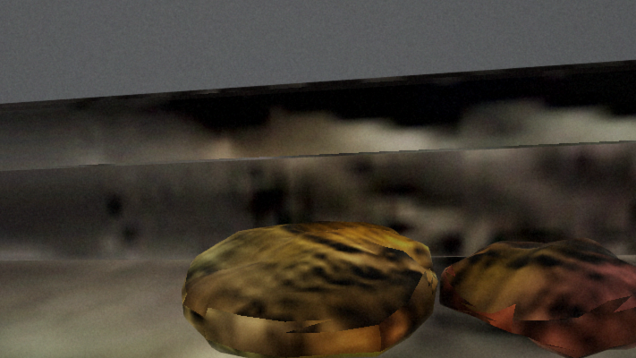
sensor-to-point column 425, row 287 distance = 11.6 centimetres
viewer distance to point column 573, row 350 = 10.1 centimetres
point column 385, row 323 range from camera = 10.3 centimetres
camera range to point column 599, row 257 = 11.5 centimetres
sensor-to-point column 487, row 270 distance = 12.1 centimetres
